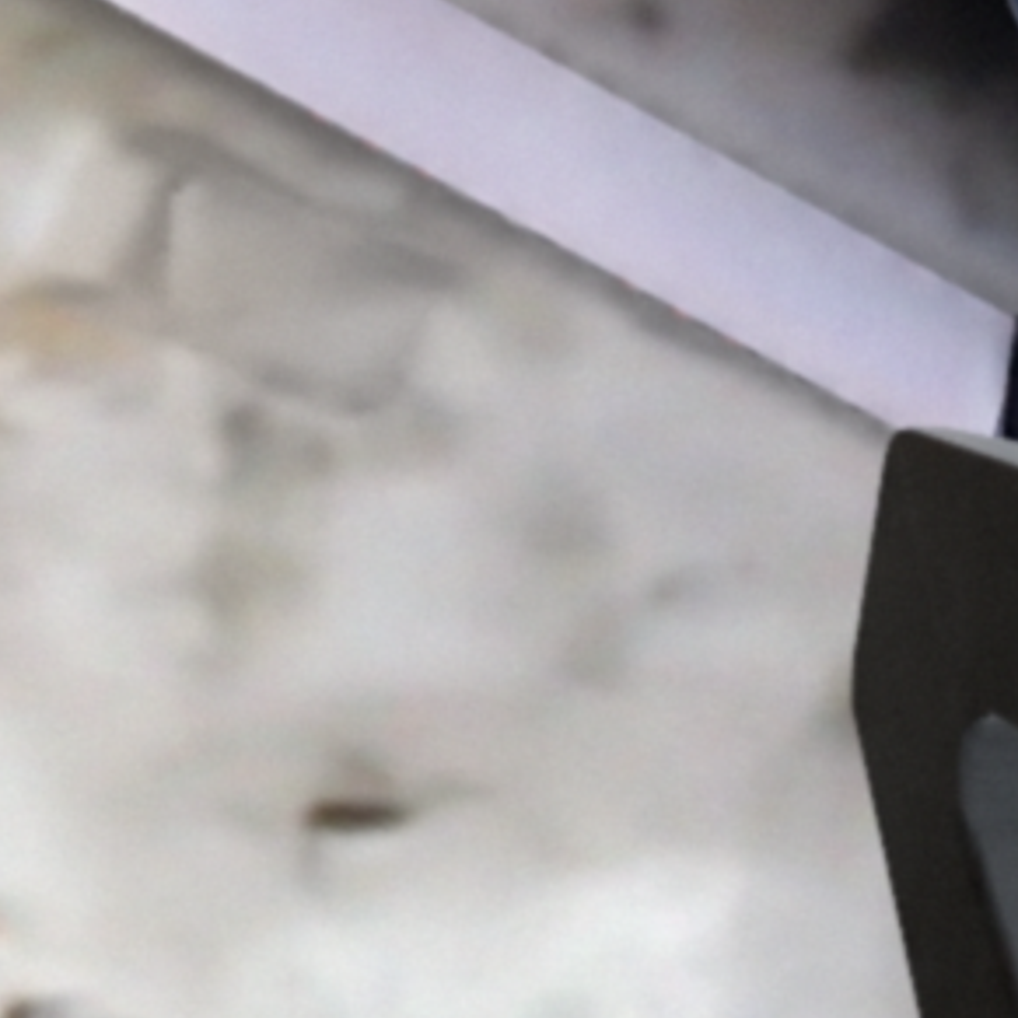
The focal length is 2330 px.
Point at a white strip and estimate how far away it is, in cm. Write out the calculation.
Location: (302, 33)
Edge pixels: (395, 160), (472, 17)
Apparent span = √((472 - 395)² + (160 - 17)²) = 162 px
Physical span ≈ 1.8 cm
Distance from the camera = focal length · physical span / apparent span = 2330 · 1.8 / 162 = 25.9 cm
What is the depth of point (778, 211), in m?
0.25
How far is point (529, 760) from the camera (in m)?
0.25
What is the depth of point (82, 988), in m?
0.25
